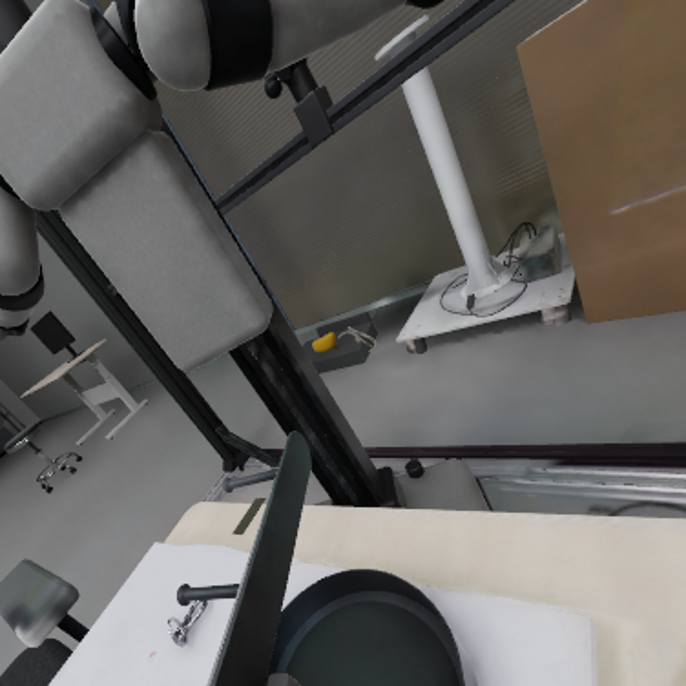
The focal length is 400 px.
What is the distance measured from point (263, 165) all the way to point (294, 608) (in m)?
0.898

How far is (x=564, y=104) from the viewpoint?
1.346m

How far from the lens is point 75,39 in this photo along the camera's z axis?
0.409 metres

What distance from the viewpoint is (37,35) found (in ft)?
1.319

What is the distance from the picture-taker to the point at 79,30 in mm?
410

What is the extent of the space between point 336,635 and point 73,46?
60.3cm

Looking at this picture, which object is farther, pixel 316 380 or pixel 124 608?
pixel 316 380

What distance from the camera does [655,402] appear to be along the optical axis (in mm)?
1214

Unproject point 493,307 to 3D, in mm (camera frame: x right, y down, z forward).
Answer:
(544, -94, 1822)

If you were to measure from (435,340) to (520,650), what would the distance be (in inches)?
71.61

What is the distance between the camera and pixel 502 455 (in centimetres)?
117.0

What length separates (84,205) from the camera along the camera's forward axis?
1.593 feet

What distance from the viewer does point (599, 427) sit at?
1.206 metres

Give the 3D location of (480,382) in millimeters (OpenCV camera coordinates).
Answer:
(455, 182, 1602)

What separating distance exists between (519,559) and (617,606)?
0.062m

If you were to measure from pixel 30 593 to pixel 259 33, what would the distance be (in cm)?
75.6

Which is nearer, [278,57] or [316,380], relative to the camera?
[278,57]

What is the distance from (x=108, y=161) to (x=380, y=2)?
329 millimetres

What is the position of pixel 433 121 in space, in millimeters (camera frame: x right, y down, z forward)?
(269, -766, 1742)

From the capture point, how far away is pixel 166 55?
0.374 m
